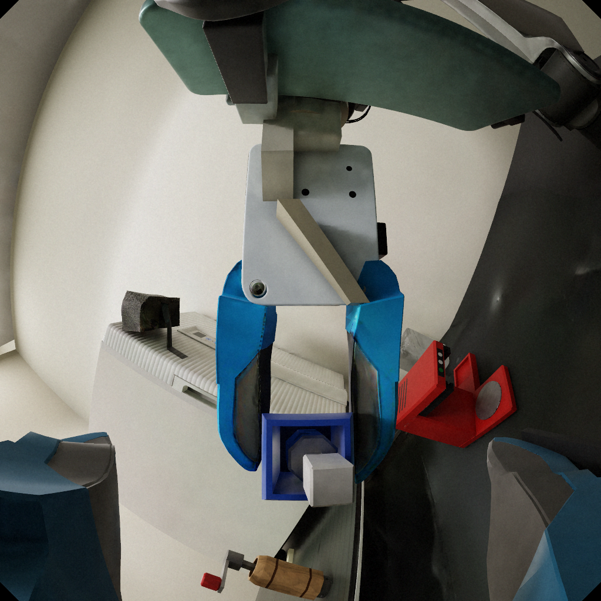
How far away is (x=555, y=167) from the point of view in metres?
0.32

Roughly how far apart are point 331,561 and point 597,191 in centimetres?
62.2

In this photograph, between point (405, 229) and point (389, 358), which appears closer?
point (389, 358)

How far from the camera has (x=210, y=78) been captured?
0.303 feet

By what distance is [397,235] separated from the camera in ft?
2.02

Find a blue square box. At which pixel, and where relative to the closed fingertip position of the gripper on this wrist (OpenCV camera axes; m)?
(316,455), offset (-0.002, 0.004, 0.031)

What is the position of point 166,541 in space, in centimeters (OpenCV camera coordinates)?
(-50.9, 91.4, 71.4)

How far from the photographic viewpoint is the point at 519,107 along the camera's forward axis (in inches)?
3.00

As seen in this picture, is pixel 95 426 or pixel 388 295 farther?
pixel 95 426

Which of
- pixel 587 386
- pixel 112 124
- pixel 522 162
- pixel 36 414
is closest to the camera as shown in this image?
pixel 587 386

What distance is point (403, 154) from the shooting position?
1.874ft

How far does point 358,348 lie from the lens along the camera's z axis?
13.1cm

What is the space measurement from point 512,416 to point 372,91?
41.2 centimetres

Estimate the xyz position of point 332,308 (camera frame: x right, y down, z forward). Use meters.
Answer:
(0.078, 0.019, 0.684)

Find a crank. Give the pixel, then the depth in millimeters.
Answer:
(232, 562), 225 millimeters

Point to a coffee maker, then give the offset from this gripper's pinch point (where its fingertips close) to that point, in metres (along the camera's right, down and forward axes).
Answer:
[422,392], offset (0.149, 0.059, 0.255)

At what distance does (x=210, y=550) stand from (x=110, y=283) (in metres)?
0.85

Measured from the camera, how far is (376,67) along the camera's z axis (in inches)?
3.15

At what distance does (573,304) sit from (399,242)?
1.369ft

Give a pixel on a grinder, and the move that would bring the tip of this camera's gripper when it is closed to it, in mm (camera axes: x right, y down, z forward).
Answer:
(295, 574), offset (-14, 263, 150)

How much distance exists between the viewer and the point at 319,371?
2.124 ft
